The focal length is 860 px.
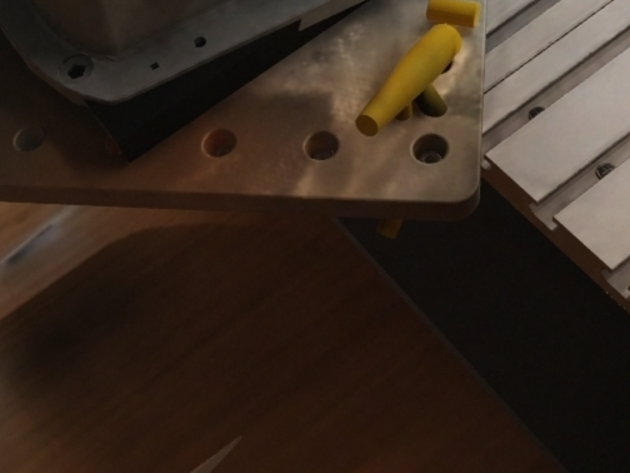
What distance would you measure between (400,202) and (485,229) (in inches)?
27.48

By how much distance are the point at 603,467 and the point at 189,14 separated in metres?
0.697

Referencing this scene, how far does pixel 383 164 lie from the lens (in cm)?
35.5

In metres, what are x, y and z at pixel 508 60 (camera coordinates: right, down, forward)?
(0.087, -0.079, 0.389)

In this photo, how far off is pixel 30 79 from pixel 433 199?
202mm

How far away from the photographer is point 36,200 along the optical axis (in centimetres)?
38.7

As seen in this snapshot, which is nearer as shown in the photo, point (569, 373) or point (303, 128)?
point (303, 128)

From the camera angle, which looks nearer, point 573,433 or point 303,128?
point 303,128

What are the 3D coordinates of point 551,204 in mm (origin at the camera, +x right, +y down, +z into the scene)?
(99, -14, 366)

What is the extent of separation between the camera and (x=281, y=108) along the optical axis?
376mm

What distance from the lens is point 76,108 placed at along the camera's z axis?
1.289 ft

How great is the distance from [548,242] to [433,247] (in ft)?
0.429

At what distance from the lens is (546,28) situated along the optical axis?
394mm

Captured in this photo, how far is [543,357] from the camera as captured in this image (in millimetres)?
944

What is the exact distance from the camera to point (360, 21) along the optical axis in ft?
1.286

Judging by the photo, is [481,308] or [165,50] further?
[481,308]

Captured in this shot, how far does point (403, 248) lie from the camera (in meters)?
1.028

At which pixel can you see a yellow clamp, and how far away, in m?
(396, 104), 0.338 m
